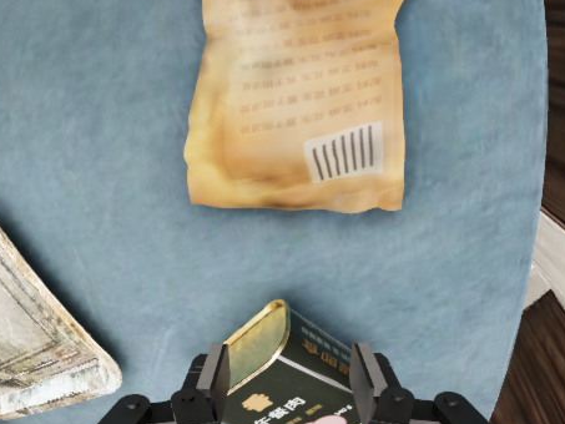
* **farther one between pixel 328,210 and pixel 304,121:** Pixel 328,210
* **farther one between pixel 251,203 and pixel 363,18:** Pixel 251,203
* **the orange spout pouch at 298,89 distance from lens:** 17.3 cm
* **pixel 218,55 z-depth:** 17.1 cm
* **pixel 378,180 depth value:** 19.6 cm
